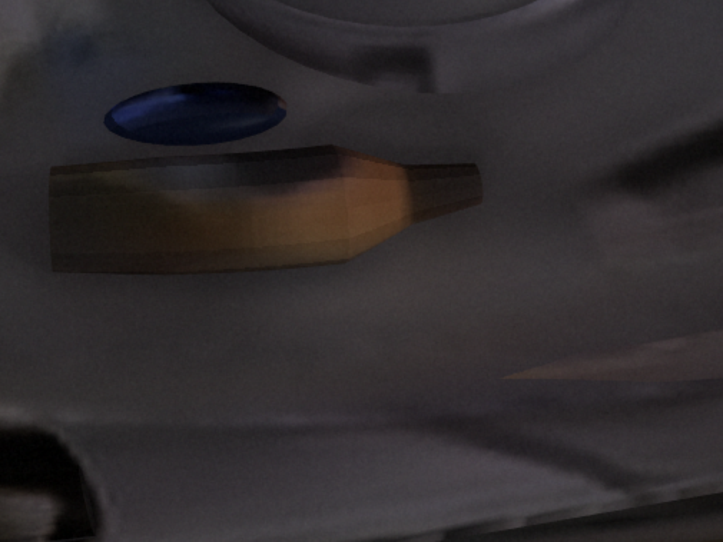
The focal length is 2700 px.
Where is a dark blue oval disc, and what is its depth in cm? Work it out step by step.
Location: (204, 102)
Edge pixels: (104, 120), (286, 108)
Span in pixels = sqrt((286 - 104)^2 + (120 - 108)^2) = 182 px
Real span: about 3.2 cm
Depth = focal length * real span / span in pixels = 2700 * 3.2 / 182 = 47.5 cm
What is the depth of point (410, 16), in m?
0.497
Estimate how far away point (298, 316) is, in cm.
43.9
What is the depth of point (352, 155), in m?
0.446
